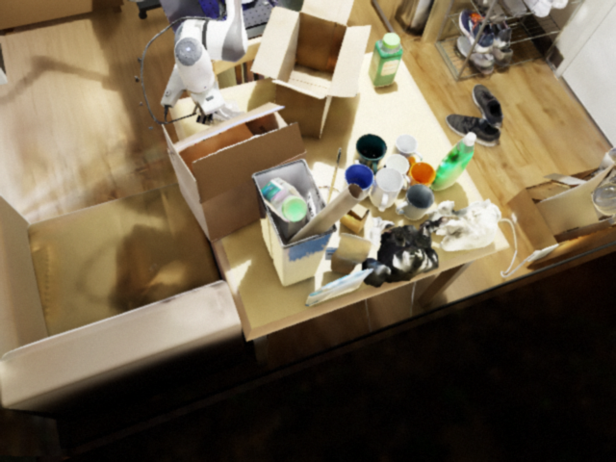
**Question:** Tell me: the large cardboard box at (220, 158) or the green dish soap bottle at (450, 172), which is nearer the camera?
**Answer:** the large cardboard box

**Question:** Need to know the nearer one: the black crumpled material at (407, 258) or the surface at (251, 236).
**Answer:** the black crumpled material at (407, 258)

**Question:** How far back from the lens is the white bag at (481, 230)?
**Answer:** around 1.48 m

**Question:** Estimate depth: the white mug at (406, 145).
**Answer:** around 1.74 m

